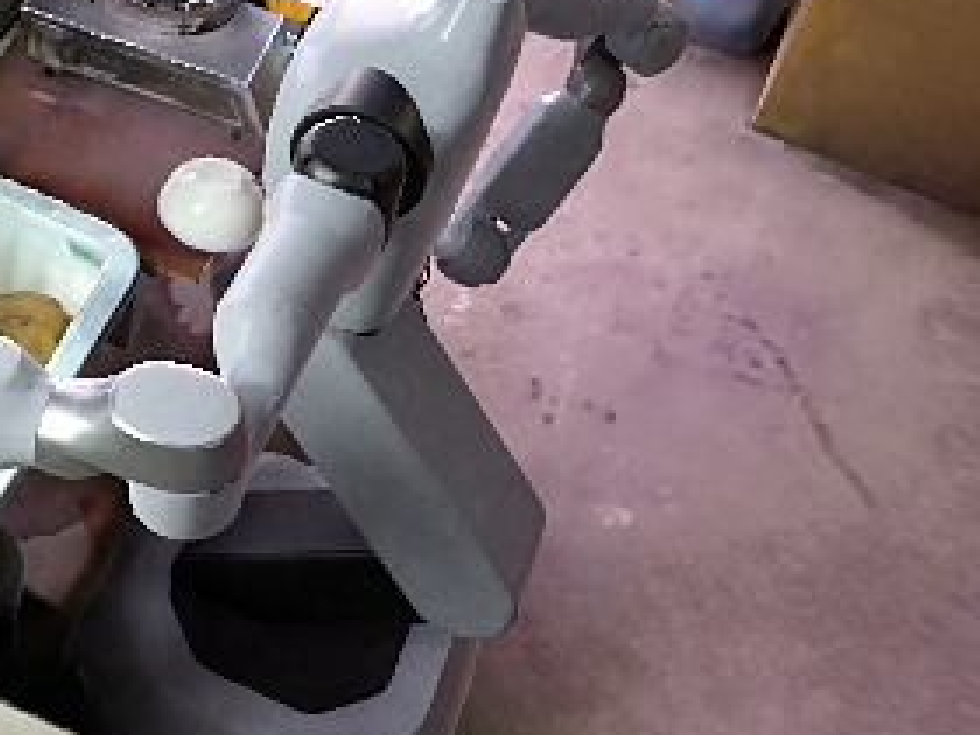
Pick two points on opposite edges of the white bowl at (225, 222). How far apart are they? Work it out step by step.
Actual span ≈ 12.3 cm
Edge pixels: (211, 157), (211, 252)
Span in the image = 252 - 157 = 95 px
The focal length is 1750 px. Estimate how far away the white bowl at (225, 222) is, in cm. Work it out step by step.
Distance = focal length · actual span / span in the image = 1750 · 12.3 / 95 = 226.6 cm
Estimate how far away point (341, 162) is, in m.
1.546
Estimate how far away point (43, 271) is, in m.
2.235
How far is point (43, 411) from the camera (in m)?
1.328
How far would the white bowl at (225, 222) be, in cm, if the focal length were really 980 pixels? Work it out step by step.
Distance = focal length · actual span / span in the image = 980 · 12.3 / 95 = 126.9 cm
